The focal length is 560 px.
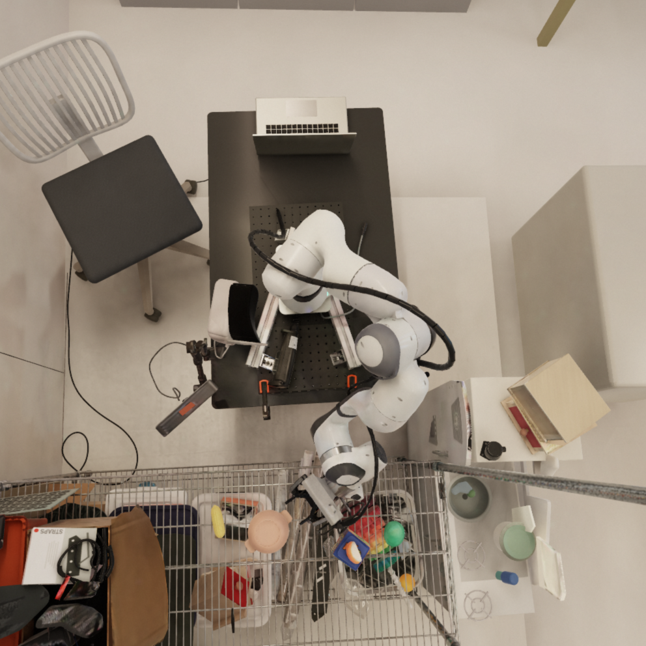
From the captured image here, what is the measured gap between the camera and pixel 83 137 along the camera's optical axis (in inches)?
82.23

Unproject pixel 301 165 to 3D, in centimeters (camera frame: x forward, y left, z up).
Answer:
(187.4, 7.1, 52.8)

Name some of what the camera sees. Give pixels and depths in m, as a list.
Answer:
- office chair (111,210): 2.108 m
- cardboard box (134,585): 1.487 m
- laptop (302,130): 1.885 m
- wooden box (562,386): 1.455 m
- white box (42,563): 1.351 m

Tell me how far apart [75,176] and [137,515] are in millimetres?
1299

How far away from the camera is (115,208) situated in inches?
83.08

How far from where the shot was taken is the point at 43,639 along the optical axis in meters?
1.35

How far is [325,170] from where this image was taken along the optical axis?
1875mm

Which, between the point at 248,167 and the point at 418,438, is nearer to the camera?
the point at 248,167

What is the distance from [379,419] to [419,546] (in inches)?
41.55

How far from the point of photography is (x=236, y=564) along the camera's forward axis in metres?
1.63

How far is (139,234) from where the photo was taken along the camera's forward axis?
6.865 ft

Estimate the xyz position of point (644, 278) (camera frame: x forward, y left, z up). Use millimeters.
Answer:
(1902, -1092, 152)

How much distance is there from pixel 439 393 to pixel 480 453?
28.7 centimetres

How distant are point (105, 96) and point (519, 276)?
6.110ft

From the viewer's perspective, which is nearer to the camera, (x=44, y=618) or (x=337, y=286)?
(x=337, y=286)

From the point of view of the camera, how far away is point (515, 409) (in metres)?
1.63

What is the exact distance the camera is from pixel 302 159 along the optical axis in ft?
6.17

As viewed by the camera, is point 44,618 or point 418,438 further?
point 418,438
